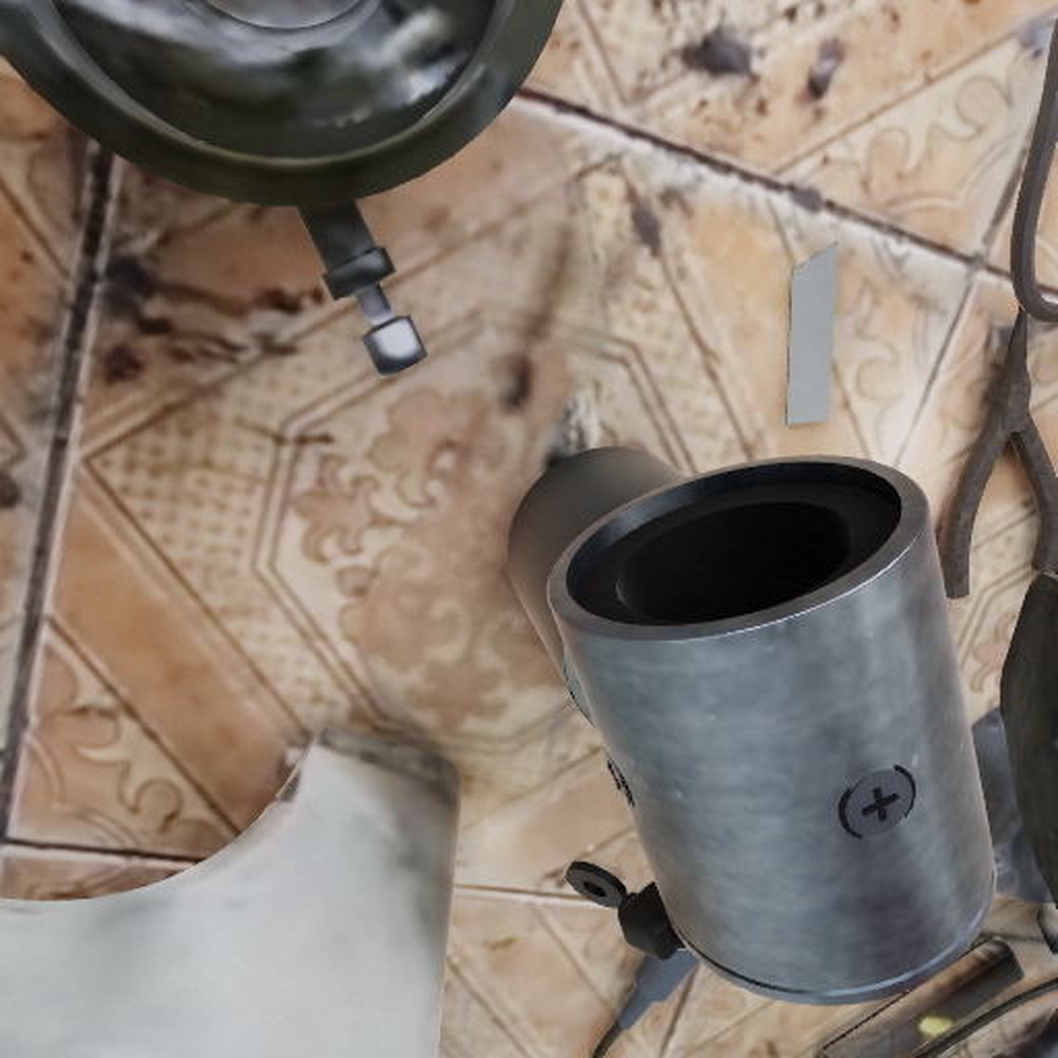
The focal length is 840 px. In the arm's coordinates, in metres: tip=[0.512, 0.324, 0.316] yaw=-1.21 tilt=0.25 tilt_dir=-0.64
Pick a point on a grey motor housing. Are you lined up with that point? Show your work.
Grey motor housing: pixel (786, 782)
Where the gripper would land: (370, 359)
Offset right in the image ≈ 0.071 m
Offset up in the image ≈ -0.065 m
Image right, in the arm's axes = (cos(yaw), sin(yaw)) = (cos(-1.21), sin(-1.21)) = (0.353, -0.936)
Image up, in the arm's axes = (-sin(yaw), cos(yaw)) = (0.936, 0.353)
Move = offset right × image right + offset up × image up = 0.071 × (0.353, -0.936) + (-0.065) × (0.936, 0.353) = (-0.036, -0.089) m
New position = tip + move = (0.512, 0.324) + (-0.036, -0.089) = (0.476, 0.235) m
Distance to move = √((-0.036)² + (-0.089)²) = 0.096 m
Lined up (within 0.02 m)? 0.096 ≥ 0.02, so no
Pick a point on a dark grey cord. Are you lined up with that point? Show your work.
Dark grey cord: pixel (1017, 257)
Where the gripper would land: (370, 359)
Offset right in the image ≈ 0.216 m
Offset up in the image ≈ 0.033 m
Image right, in the arm's axes = (cos(yaw), sin(yaw)) = (cos(-1.21), sin(-1.21)) = (0.353, -0.936)
Image up, in the arm's axes = (-sin(yaw), cos(yaw)) = (0.936, 0.353)
Move = offset right × image right + offset up × image up = 0.216 × (0.353, -0.936) + 0.033 × (0.936, 0.353) = (0.107, -0.191) m
New position = tip + move = (0.512, 0.324) + (0.107, -0.191) = (0.619, 0.133) m
Distance to move = √(0.107² + (-0.191)²) = 0.219 m
Lined up (within 0.02 m)? 0.219 ≥ 0.02, so no
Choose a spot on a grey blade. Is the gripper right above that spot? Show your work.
Grey blade: pixel (815, 300)
Where the gripper would land: (370, 359)
Offset right in the image ≈ 0.163 m
Offset up in the image ≈ 0.018 m
Image right, in the arm's axes = (cos(yaw), sin(yaw)) = (cos(-1.21), sin(-1.21)) = (0.353, -0.936)
Image up, in the arm's axes = (-sin(yaw), cos(yaw)) = (0.936, 0.353)
Move = offset right × image right + offset up × image up = 0.163 × (0.353, -0.936) + 0.018 × (0.936, 0.353) = (0.074, -0.146) m
New position = tip + move = (0.512, 0.324) + (0.074, -0.146) = (0.586, 0.178) m
Distance to move = √(0.074² + (-0.146)²) = 0.164 m
Lined up (within 0.02 m)? 0.164 ≥ 0.02, so no
